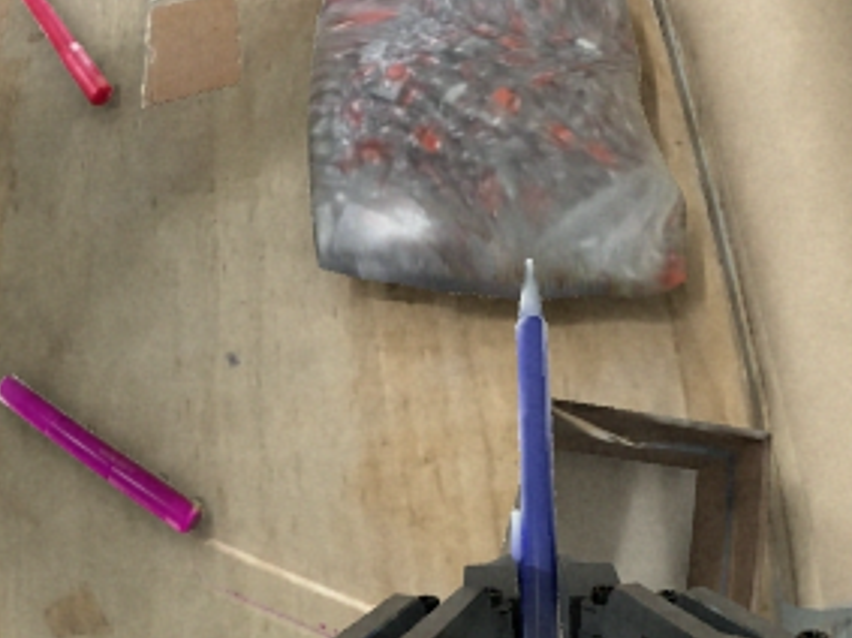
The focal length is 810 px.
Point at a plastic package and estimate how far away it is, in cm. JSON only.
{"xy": [540, 148], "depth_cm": 36.2}
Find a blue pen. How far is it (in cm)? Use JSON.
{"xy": [531, 576], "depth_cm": 21.3}
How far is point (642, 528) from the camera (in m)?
0.369
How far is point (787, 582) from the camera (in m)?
0.410
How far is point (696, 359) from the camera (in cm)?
39.0
